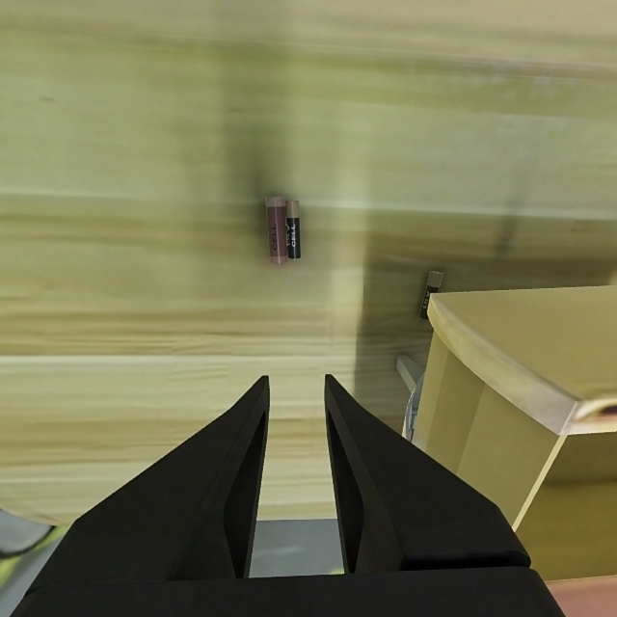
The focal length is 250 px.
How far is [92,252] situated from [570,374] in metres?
0.288

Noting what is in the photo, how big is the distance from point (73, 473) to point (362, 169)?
0.446 metres

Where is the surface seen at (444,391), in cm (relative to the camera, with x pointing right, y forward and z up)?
(6.4, 11.8, -3.9)

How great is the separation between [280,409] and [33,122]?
0.300 m

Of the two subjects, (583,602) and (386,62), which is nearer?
(583,602)

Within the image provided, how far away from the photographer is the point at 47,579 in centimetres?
3.3

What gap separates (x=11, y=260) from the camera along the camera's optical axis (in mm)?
201

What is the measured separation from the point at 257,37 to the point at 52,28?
0.405 ft

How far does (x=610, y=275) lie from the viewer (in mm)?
236

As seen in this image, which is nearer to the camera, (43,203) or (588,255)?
(43,203)

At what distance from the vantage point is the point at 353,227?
0.677 feet

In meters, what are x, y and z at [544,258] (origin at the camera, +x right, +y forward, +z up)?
(0.213, 0.226, 0.045)

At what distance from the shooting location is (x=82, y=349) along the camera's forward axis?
0.767ft

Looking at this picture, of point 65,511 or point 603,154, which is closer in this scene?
point 603,154

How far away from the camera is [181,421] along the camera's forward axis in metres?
0.273

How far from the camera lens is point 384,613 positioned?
0.031 m

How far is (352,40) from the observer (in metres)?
0.162
